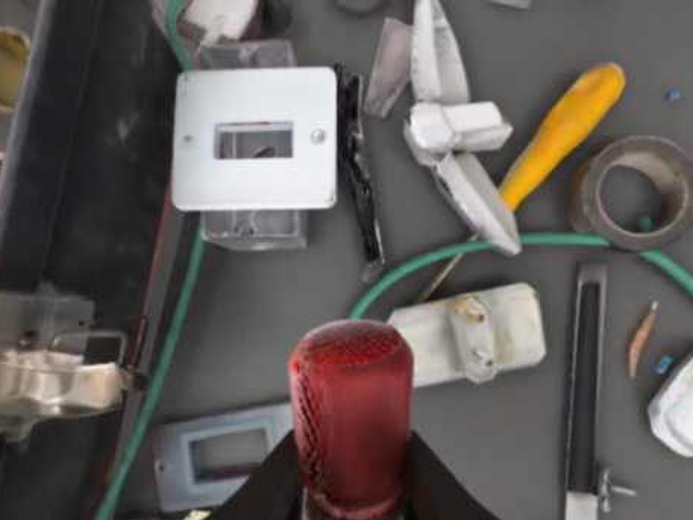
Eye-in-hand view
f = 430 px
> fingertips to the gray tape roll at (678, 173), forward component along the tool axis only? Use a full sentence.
The fingertips would draw level with the gray tape roll at (678, 173) after a forward move of 5.4 inches.
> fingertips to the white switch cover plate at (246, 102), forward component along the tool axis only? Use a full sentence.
The fingertips would draw level with the white switch cover plate at (246, 102) after a forward move of 5.2 inches.
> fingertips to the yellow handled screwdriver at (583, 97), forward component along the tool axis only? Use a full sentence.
The fingertips would draw level with the yellow handled screwdriver at (583, 97) after a forward move of 6.0 inches.
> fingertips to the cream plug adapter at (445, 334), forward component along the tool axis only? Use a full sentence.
The fingertips would draw level with the cream plug adapter at (445, 334) after a forward move of 4.2 inches.
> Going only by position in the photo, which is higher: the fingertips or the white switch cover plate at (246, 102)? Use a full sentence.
The white switch cover plate at (246, 102) is higher in the photo.
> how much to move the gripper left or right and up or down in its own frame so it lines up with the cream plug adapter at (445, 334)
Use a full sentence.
Aligning the claw with the cream plug adapter at (445, 334) in the gripper's own frame takes 1.8 inches right and 1.0 inches down.
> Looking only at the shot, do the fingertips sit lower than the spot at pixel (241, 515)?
No.
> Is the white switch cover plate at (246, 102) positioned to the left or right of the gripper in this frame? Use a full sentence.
Horizontally, the white switch cover plate at (246, 102) is offset from the gripper to the left.
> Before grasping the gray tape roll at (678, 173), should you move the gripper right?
Yes
